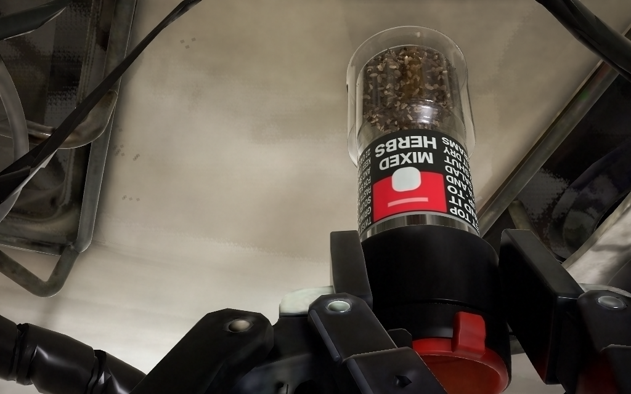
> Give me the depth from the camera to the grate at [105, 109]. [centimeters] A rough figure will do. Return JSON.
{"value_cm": 24}
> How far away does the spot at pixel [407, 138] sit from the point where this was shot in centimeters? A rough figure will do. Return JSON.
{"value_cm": 19}
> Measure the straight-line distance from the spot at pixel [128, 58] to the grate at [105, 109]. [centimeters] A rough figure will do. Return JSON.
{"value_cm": 15}
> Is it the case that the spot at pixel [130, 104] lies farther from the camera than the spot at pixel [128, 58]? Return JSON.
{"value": true}
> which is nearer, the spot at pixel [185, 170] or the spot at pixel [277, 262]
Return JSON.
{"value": "spot at pixel [185, 170]"}
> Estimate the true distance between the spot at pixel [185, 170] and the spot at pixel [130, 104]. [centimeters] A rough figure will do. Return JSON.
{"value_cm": 4}
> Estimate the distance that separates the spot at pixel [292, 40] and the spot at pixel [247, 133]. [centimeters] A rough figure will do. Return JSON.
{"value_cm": 5}
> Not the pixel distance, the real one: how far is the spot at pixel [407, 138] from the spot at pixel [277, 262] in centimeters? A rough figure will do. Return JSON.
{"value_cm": 15}
